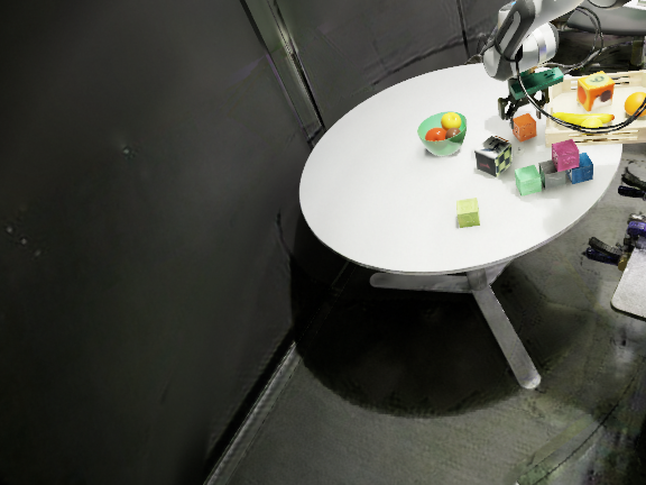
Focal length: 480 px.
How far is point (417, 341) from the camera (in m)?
1.95
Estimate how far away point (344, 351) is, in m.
2.01
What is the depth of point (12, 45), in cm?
103.4
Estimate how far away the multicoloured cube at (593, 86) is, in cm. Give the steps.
Physical size ≈ 9.9 cm
Opposite edges: (590, 75), (600, 107)
Apparent size = sqrt((600 - 590)^2 + (107 - 75)^2) = 34 px
Depth = focal length * physical size / apparent size = 480 * 9.9 / 34 = 139.8 cm
